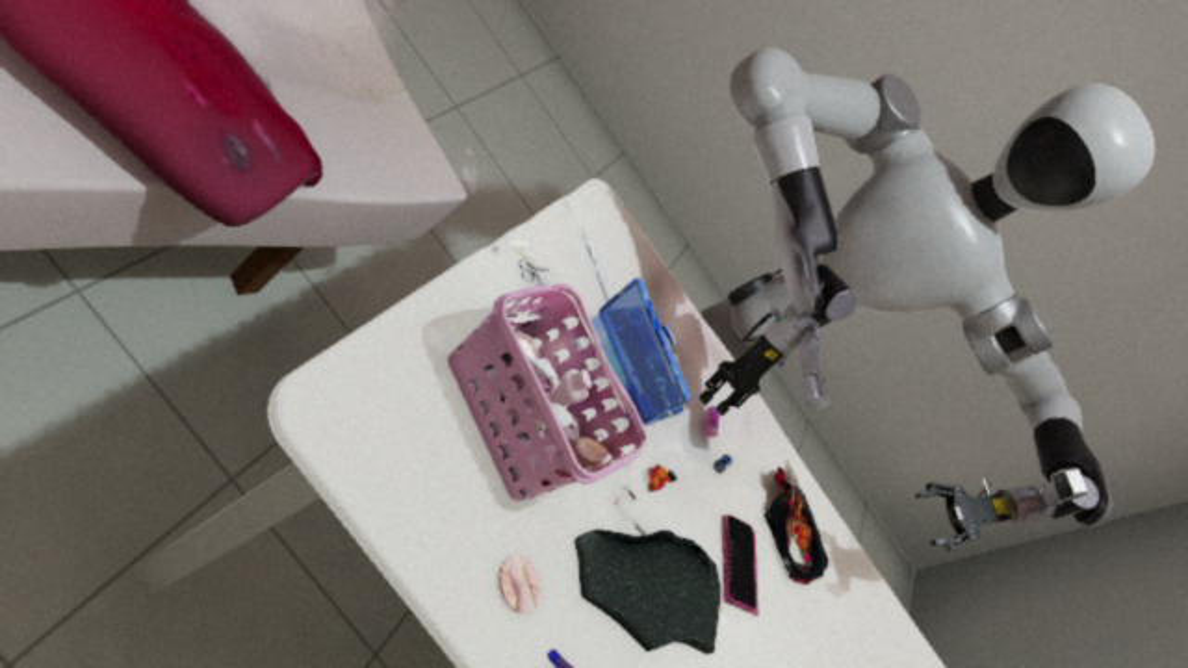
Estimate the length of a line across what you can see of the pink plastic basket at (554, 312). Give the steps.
Physical span ≈ 25.0 cm
Opposite edges: (500, 296), (587, 483)
Span in the image = sqrt((587 - 500)^2 + (483 - 296)^2) = 206 px
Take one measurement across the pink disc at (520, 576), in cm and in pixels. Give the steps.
Physical span ≈ 7.1 cm
Opposite edges: (520, 555), (520, 614)
Span in the image = 614 - 555 = 59 px
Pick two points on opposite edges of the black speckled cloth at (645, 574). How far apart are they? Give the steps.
Physical span ≈ 15.2 cm
Opposite edges: (644, 649), (647, 534)
Span in the image = sqrt((647 - 644)^2 + (649 - 534)^2) = 115 px
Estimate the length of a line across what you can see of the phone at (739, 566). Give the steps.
Physical span ≈ 15.3 cm
Opposite edges: (737, 518), (741, 610)
Span in the image = sqrt((741 - 737)^2 + (610 - 518)^2) = 92 px
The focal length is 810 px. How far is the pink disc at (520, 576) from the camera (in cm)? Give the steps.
Distance from the camera = focal length * physical span / span in the image = 810 * 7.1 / 59 = 97.5 cm
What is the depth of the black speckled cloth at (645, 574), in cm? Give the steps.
Distance from the camera = focal length * physical span / span in the image = 810 * 15.2 / 115 = 107.1 cm
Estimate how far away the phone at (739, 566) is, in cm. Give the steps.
Distance from the camera = focal length * physical span / span in the image = 810 * 15.3 / 92 = 134.7 cm
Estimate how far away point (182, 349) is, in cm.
162.2
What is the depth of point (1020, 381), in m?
1.486
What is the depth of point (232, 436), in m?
1.620
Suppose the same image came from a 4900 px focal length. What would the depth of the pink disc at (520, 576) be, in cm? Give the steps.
Distance from the camera = focal length * physical span / span in the image = 4900 * 7.1 / 59 = 589.7 cm
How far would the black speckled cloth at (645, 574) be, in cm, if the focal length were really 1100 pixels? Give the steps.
Distance from the camera = focal length * physical span / span in the image = 1100 * 15.2 / 115 = 145.4 cm
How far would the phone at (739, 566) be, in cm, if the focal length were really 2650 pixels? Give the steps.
Distance from the camera = focal length * physical span / span in the image = 2650 * 15.3 / 92 = 440.7 cm
